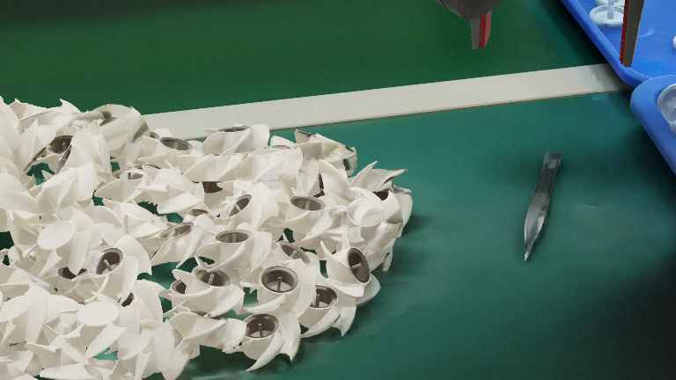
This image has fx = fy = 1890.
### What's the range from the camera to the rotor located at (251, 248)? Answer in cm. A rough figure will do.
112 centimeters

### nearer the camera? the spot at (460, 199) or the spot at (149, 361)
the spot at (149, 361)

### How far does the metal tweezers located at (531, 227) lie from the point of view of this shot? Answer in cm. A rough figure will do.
120 centimeters

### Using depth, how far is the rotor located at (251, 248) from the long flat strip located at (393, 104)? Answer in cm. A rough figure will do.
27 centimeters

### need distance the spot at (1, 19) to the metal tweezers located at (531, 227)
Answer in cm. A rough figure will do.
50 centimeters

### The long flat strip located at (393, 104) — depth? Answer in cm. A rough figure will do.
135 centimeters

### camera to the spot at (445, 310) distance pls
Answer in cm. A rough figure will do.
114 centimeters

